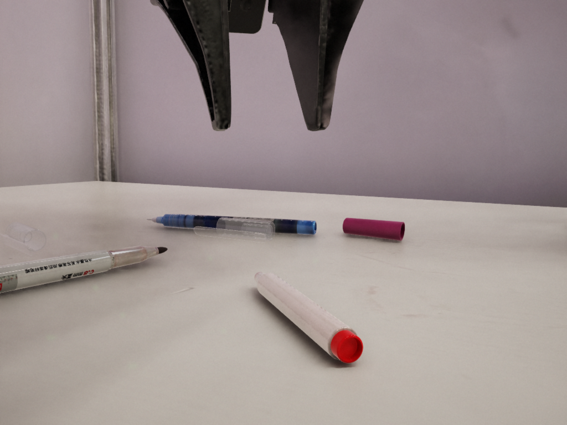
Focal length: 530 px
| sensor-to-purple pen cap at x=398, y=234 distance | 33.1 cm. |
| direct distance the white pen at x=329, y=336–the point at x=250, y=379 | 2.5 cm. |
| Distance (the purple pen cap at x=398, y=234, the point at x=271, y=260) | 9.7 cm. |
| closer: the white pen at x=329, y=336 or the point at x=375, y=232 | The white pen at x=329, y=336. |
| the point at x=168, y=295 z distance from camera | 21.0 cm. |
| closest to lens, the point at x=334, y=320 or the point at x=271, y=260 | The point at x=334, y=320. |
